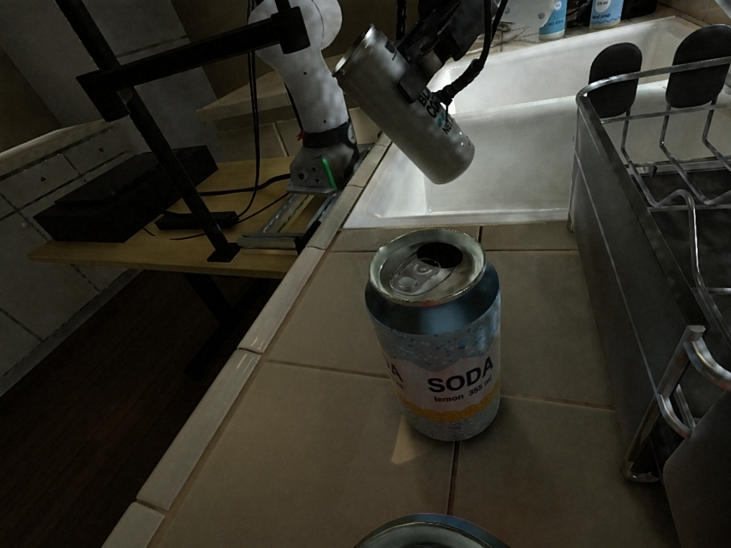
[request] how far is it the surface at (386, 110) to the silver can at (432, 155)
Use meters.
[reply] 0.063 m.
[request] how far is it the dish rack at (655, 295) to the black rectangular box at (102, 191)
Use meters.
[reply] 1.370 m.
[request] how far is it the surface at (25, 495) to the surface at (445, 39)
Use meters.
[reply] 2.006 m.
[request] how far is it the surface at (633, 410) to the surface at (499, 8)
Use meters.
[reply] 0.262 m.
[request] how far is it the surface at (360, 358) to the surface at (662, 439)
Use meters.
[reply] 0.187 m.
[request] Tell me which of the silver can at (432, 155) and the dish rack at (655, 295) sits nearer to the lens.
[reply] The dish rack.
[request] Estimate depth: the black rectangular box at (102, 191). Use meters.
[reply] 1.088 m.
